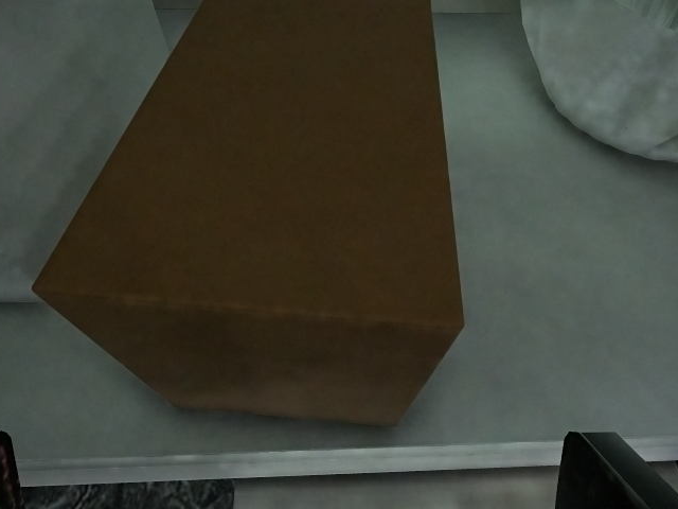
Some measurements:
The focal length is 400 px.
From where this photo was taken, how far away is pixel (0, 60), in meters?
It's roughly 0.127 meters from the lens.

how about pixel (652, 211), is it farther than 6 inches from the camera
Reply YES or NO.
YES

